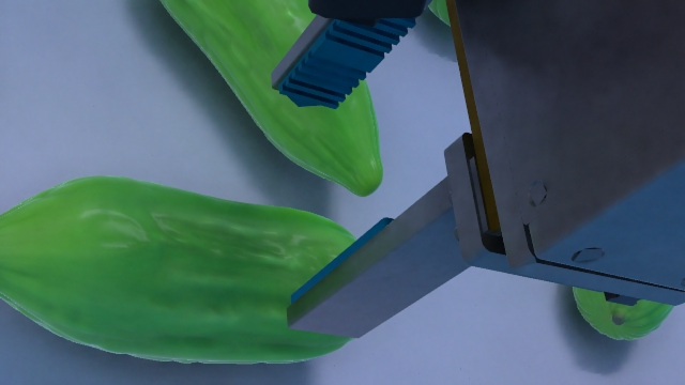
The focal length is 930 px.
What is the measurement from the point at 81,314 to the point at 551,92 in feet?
0.492

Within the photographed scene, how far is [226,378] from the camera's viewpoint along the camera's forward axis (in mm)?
311

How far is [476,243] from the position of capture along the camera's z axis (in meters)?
0.170

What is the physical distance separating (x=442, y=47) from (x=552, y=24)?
0.315 m

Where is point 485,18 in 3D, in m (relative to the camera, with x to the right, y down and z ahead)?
(0.027, -0.033, 0.177)

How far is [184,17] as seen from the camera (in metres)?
0.360

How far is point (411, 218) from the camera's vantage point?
0.204 m

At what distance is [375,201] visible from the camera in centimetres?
39.0

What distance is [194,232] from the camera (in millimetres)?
270

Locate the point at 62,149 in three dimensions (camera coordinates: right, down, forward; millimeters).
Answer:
(-97, -15, 323)

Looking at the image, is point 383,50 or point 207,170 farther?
point 207,170

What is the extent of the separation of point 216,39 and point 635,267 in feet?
0.756

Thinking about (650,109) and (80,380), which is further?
(80,380)

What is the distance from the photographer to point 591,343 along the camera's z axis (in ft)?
1.367

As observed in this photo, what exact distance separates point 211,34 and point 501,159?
0.702 ft

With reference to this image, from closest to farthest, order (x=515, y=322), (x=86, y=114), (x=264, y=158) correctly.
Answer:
1. (x=86, y=114)
2. (x=264, y=158)
3. (x=515, y=322)

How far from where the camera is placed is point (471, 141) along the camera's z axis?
182 mm

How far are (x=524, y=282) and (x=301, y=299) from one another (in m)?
0.197

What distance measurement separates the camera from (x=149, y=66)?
363mm

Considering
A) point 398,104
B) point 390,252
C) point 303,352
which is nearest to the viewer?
point 390,252

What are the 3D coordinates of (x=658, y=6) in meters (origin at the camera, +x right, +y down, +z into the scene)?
(0.047, -0.028, 0.139)

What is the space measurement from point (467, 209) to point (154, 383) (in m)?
0.159
